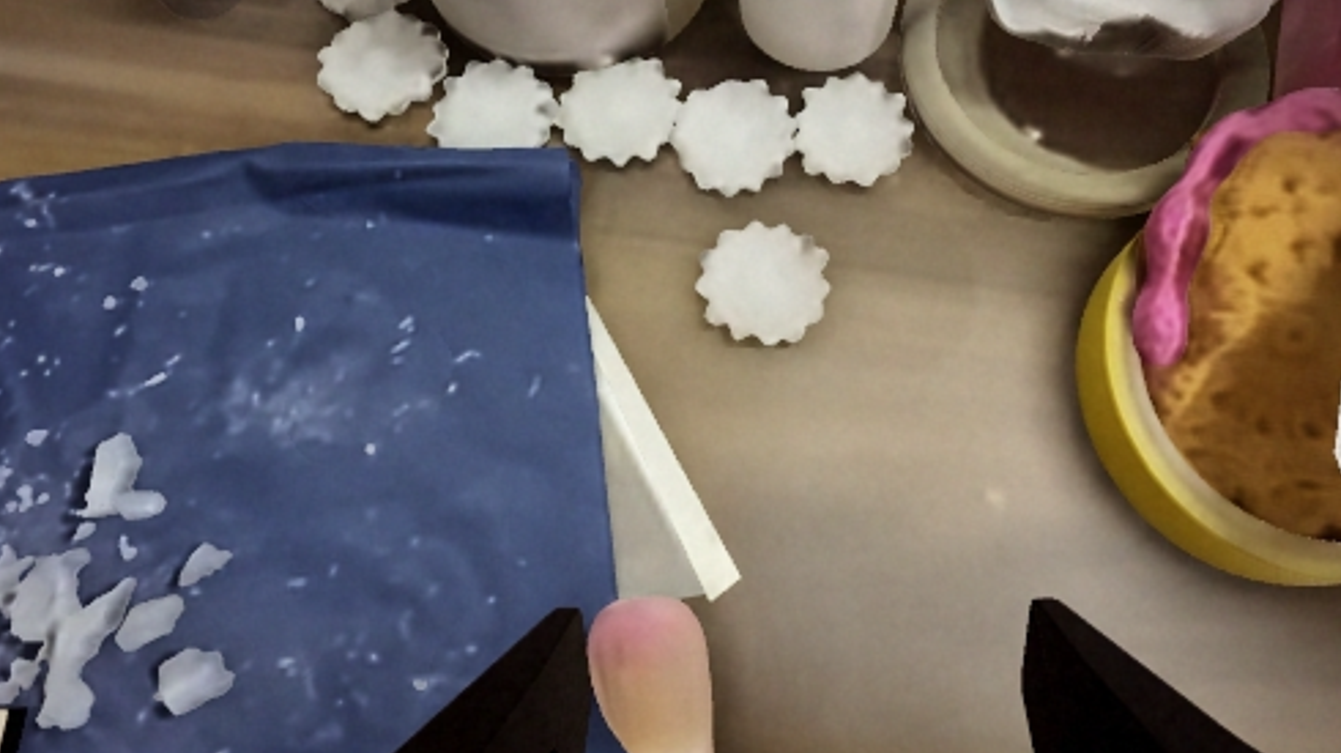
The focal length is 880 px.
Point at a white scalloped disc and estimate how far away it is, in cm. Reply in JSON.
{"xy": [764, 277], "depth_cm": 20.6}
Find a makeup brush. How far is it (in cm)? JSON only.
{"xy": [647, 688], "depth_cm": 16.8}
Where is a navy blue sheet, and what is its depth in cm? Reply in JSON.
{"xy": [463, 340], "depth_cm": 20.5}
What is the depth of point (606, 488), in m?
0.195
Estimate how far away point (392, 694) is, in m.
0.181
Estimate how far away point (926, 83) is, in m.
0.220
